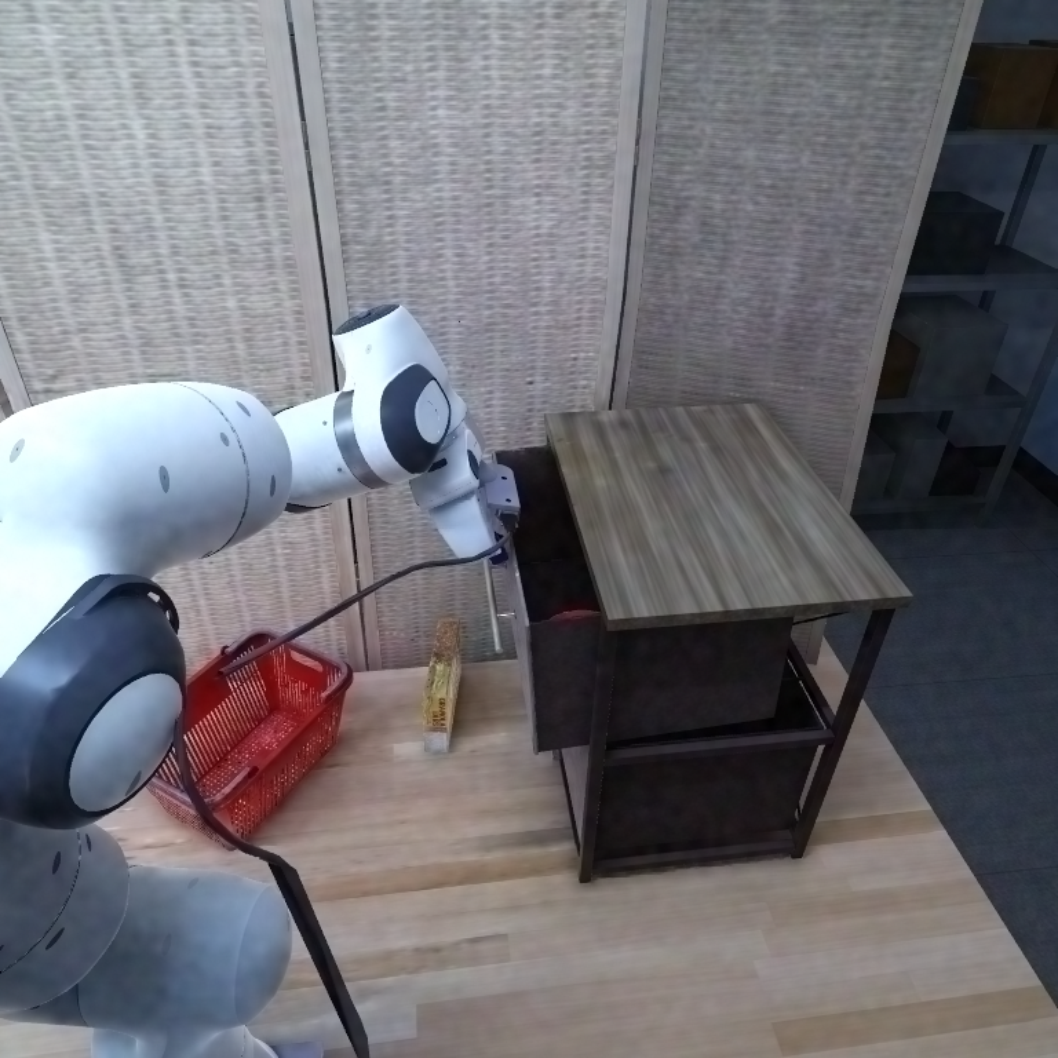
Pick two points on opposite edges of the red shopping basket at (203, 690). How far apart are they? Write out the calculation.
Physical span: about 21.4 cm
Edges: (202, 666), (312, 770)
Span in pixels = sqrt((312 - 202)^2 + (770 - 666)^2) = 151 px
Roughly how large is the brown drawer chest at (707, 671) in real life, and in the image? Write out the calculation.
Physical span: about 59.6 cm
Edges: (678, 406), (729, 859)
Span in pixels = sqrt((729 - 678)^2 + (859 - 406)^2) = 456 px
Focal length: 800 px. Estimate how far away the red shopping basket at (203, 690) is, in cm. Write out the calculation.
Distance from the camera = focal length * physical span / span in pixels = 800 * 21.4 / 151 = 113.4 cm
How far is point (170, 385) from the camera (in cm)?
47.4
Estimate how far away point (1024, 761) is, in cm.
217.6
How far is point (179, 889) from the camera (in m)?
0.594
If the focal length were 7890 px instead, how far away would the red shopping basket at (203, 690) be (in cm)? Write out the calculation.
Distance from the camera = focal length * physical span / span in pixels = 7890 * 21.4 / 151 = 1118.2 cm
